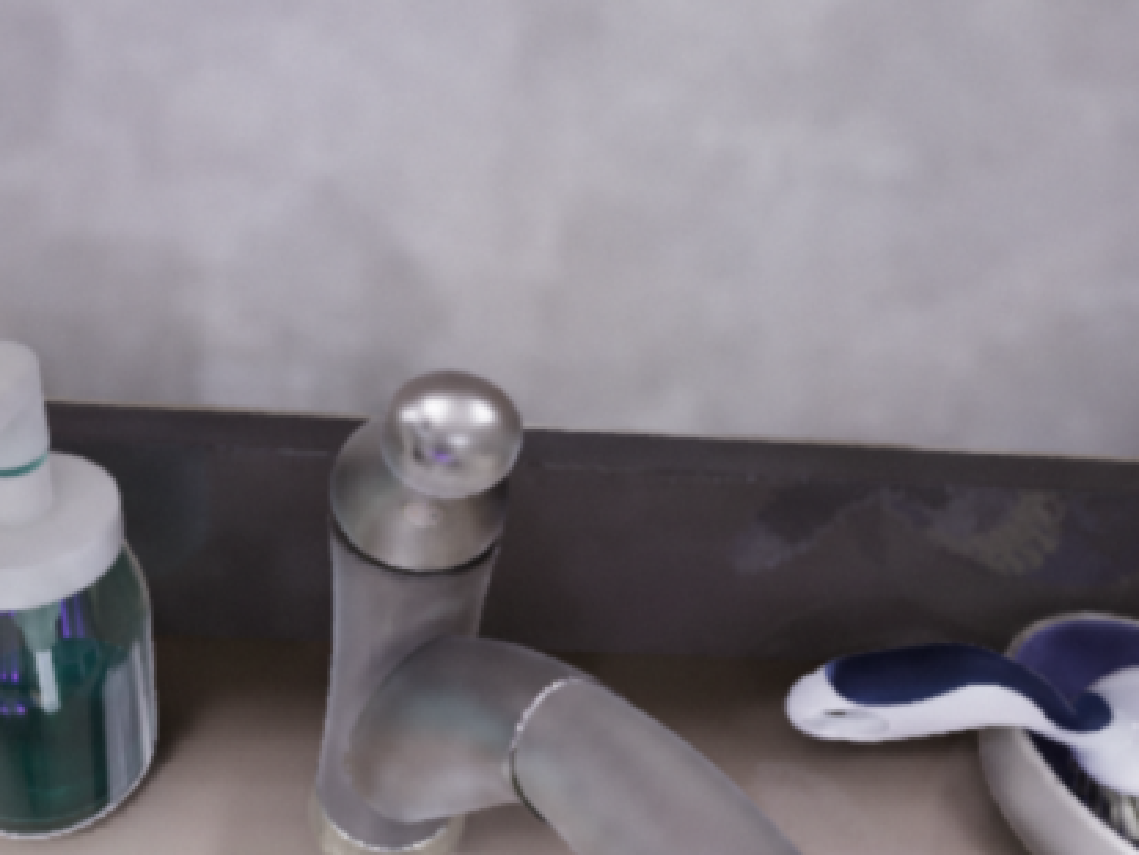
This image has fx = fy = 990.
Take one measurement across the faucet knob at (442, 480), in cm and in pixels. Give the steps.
Actual size ~ 4.5 cm
Endpoints: (376, 415), (497, 535)
Apparent size = sqrt((497 - 376)**2 + (535 - 415)**2) = 170 px
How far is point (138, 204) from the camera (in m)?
0.331
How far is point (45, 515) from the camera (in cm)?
30.0
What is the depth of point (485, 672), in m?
0.227
